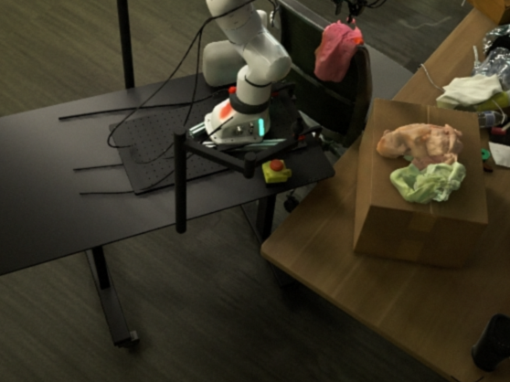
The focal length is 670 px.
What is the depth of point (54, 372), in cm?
254.3
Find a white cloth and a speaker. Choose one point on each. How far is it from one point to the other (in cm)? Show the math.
White cloth: at (468, 95), depth ~ 256.6 cm
Speaker: at (500, 329), depth ~ 185.5 cm
Difference across the image ~ 75.8 cm
Depth difference = 256.6 - 185.5 = 71.1 cm
Total distance = sqrt(difference across the image**2 + depth difference**2) = sqrt(75.8**2 + 71.1**2) = 103.9 cm
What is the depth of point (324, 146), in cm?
314.3
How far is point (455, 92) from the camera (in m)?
2.572
